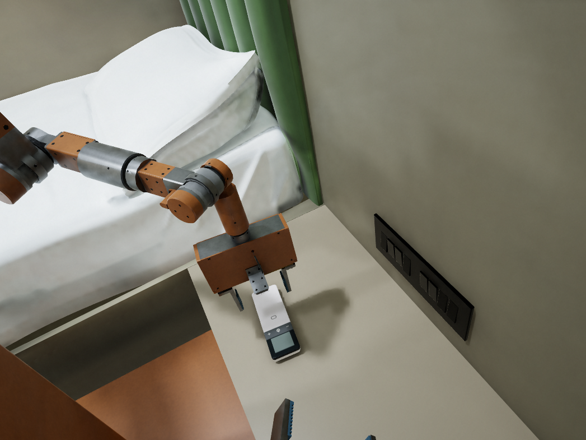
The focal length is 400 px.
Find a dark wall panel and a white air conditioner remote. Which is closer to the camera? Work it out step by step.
Dark wall panel: pixel (442, 295), depth: about 67.9 cm
White air conditioner remote: pixel (280, 320), depth: about 80.3 cm
Depths: 67.9 < 80.3
Answer: dark wall panel
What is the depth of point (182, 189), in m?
0.534
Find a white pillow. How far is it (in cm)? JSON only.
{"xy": [190, 115], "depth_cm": 85.7}
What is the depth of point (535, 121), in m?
0.379
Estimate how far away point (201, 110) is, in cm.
86.2
